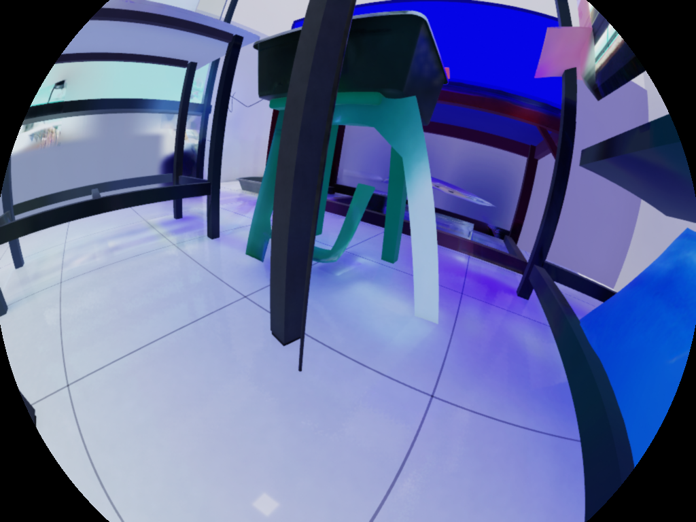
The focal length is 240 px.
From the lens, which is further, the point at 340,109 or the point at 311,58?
the point at 340,109

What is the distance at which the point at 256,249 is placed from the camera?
0.661 metres

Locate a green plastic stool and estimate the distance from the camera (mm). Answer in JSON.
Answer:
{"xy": [360, 111], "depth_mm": 444}

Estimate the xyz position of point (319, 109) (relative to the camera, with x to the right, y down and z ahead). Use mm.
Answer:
(-36, -187, 259)

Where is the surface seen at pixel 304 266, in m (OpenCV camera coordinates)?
(-0.063, 0.007, 0.346)

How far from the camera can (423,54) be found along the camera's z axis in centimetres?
37.0

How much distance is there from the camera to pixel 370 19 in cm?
32.0

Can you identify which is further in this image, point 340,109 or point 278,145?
point 278,145

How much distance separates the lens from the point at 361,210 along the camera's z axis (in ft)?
1.824

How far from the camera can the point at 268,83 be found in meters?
0.493

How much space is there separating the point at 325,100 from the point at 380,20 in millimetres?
297

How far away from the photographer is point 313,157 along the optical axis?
28.5cm

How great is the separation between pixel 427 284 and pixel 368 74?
0.453 meters

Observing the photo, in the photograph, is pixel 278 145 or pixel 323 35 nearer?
pixel 323 35

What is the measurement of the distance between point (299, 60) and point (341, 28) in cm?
7.6

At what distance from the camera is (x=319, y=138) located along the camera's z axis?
0.279 meters

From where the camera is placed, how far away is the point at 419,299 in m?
0.511

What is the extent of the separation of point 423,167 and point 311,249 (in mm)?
300
